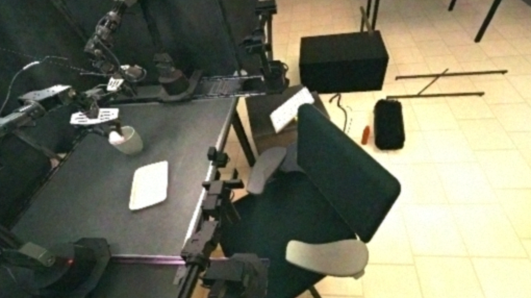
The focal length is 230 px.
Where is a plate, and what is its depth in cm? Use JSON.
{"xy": [151, 190], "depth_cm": 91.3}
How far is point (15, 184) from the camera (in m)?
0.912
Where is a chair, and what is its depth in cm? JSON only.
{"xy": [281, 213], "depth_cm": 103.3}
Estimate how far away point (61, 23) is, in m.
1.091
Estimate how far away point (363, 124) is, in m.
2.056
